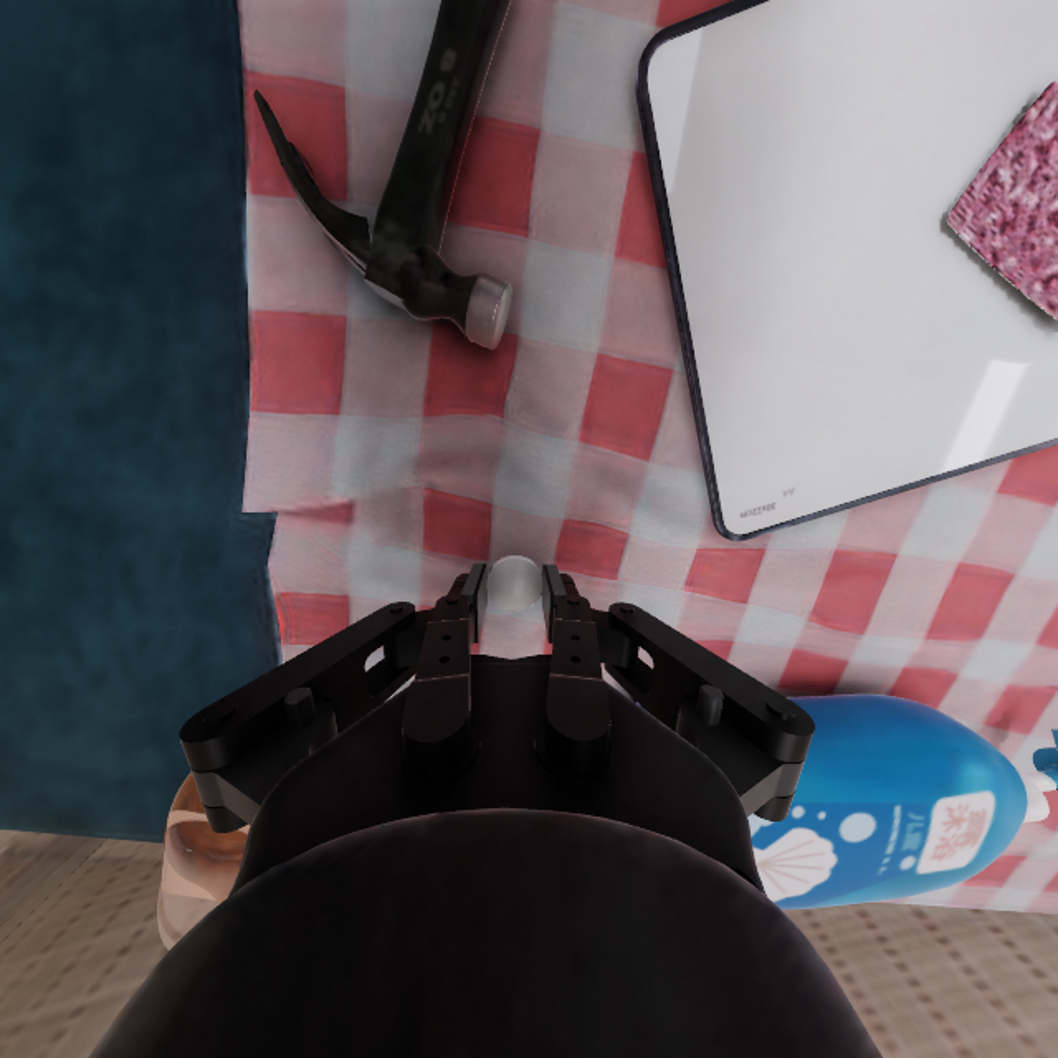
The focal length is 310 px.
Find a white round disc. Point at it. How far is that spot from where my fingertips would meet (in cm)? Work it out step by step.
Where the fingertips would meet: at (514, 590), depth ~ 15.3 cm
White round disc: at (516, 576), depth ~ 15.1 cm
Ahead = object depth - fingertip depth = 15.1 - 15.3 = -0.2 cm
Right of the fingertips ~ 0.1 cm
Down from the fingertips ~ -0.6 cm
Distance = sqrt(ahead**2 + right**2 + down**2) = sqrt((-0.2)**2 + 0.1**2 + (-0.6)**2) = 0.6 cm
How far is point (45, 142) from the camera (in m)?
0.13
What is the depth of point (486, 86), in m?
0.13
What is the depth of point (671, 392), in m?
0.16
